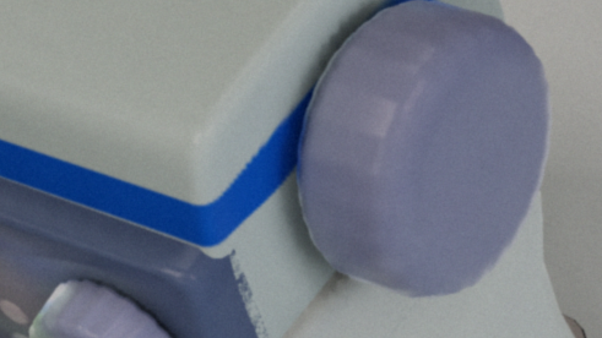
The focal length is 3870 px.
Depth estimate for the sewing machine handwheel near (473, 113), please. Report lengths in meters. Round it. Digits only.
0.94
The surface at (107, 333) — depth? Report lengths in meters. Round it. Digits only.
0.94
If I'm looking through this camera, how far away is the surface at (518, 295)? Report lengths in meters. Round it. Digits only.
1.06
Depth to the surface at (36, 290), please. Report lengths in meters. Round it. Digits only.
0.97
